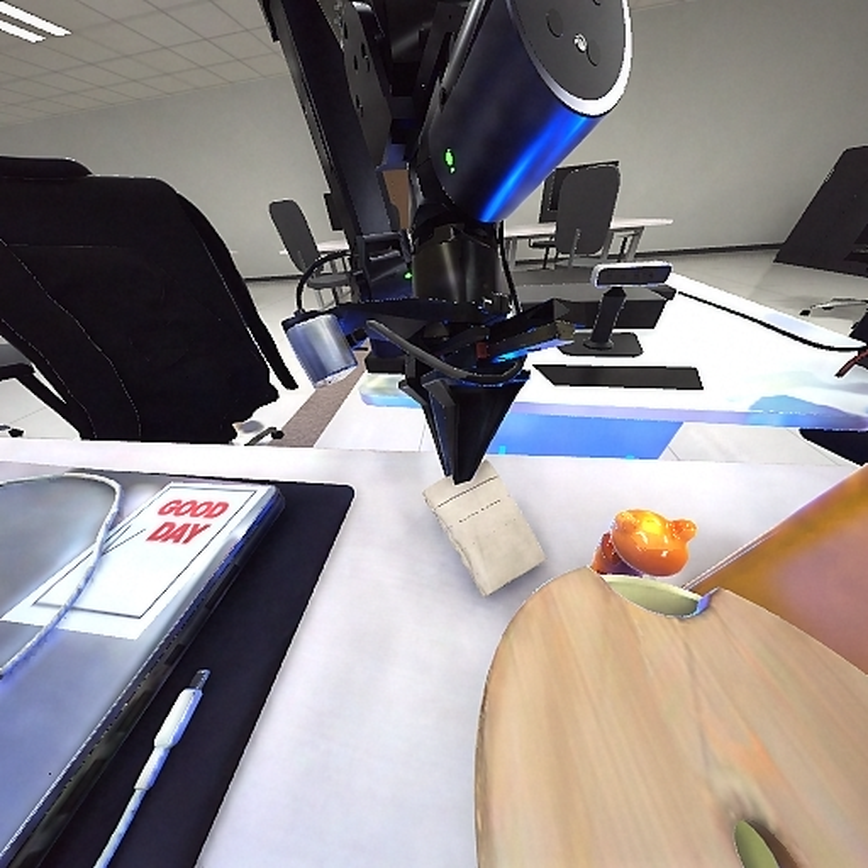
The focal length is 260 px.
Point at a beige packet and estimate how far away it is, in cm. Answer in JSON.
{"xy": [511, 541], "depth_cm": 15.8}
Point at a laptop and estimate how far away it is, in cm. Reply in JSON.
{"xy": [63, 707], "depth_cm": 11.0}
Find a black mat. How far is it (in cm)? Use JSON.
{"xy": [212, 736], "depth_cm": 11.6}
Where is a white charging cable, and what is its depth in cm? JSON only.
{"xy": [182, 711], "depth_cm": 11.8}
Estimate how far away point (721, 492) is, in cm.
19.5
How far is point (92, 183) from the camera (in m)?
0.508
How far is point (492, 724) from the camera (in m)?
0.062
